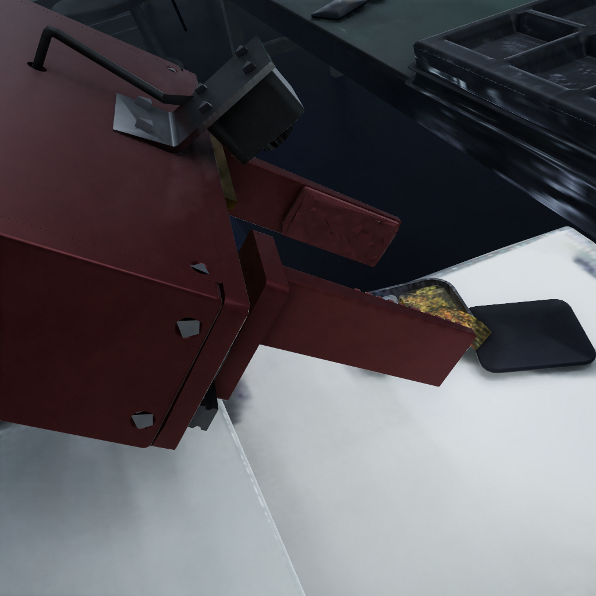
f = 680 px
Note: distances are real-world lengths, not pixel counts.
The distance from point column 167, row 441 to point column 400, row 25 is 47 cm.
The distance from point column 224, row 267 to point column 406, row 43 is 41 cm.
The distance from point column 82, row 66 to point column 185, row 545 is 14 cm.
